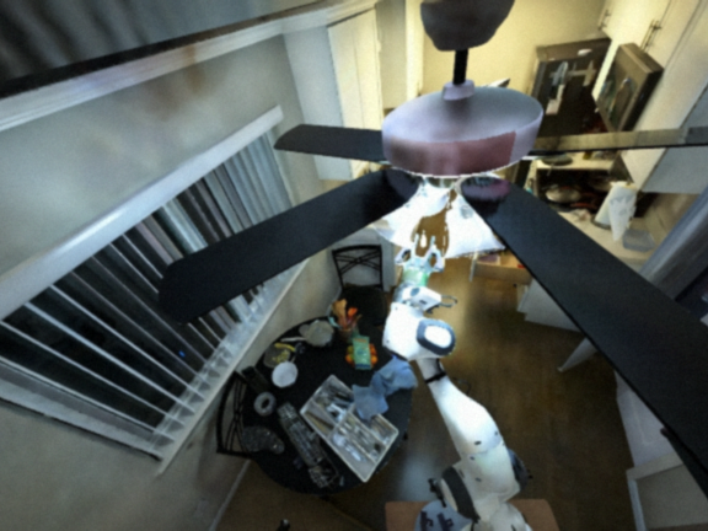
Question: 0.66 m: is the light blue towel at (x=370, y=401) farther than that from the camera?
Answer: Yes.

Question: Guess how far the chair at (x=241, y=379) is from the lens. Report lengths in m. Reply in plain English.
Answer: Looking through the camera, the chair at (x=241, y=379) is about 1.79 m away.

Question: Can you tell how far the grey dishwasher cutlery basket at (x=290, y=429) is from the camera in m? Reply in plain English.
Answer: From the lens, the grey dishwasher cutlery basket at (x=290, y=429) is about 1.47 m away.

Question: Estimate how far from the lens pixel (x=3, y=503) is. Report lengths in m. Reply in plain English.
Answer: From the viewpoint of this photo, pixel (x=3, y=503) is 0.86 m away.

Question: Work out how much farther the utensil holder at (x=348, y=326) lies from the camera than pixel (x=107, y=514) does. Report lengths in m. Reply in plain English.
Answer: From the camera, the utensil holder at (x=348, y=326) is more distant than pixel (x=107, y=514) by 0.75 m.

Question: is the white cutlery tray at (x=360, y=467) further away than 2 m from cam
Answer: No.

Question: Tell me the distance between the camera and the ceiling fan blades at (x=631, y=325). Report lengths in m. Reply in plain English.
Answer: From where the picture was taken, the ceiling fan blades at (x=631, y=325) are about 0.32 m away.

